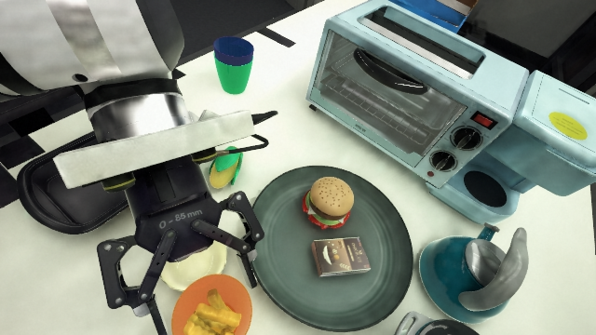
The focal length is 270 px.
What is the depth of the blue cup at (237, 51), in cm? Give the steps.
Actual size ≈ 8.2 cm
Edges: (214, 51), (254, 51)
Size in the image = 254 - 214 = 40 px
Depth = focal length × actual size / size in the image = 270 × 8.2 / 40 = 55.4 cm
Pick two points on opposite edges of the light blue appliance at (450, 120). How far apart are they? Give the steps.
Actual size ≈ 25.0 cm
Edges: (424, 178), (485, 48)
Size in the image = √((485 - 424)² + (178 - 48)²) = 144 px
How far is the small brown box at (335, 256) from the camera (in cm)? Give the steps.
Actual size ≈ 7.6 cm
Edges: (314, 258), (365, 254)
Size in the image = √((365 - 314)² + (258 - 254)²) = 51 px
Depth = focal length × actual size / size in the image = 270 × 7.6 / 51 = 40.2 cm
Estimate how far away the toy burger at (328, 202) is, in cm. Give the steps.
Actual size ≈ 7.9 cm
Edges: (314, 224), (343, 181)
Size in the image = √((343 - 314)² + (224 - 181)²) = 52 px
Depth = focal length × actual size / size in the image = 270 × 7.9 / 52 = 41.0 cm
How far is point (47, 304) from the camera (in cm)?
31.4
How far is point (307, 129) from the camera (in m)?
0.57
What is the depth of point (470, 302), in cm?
34.7
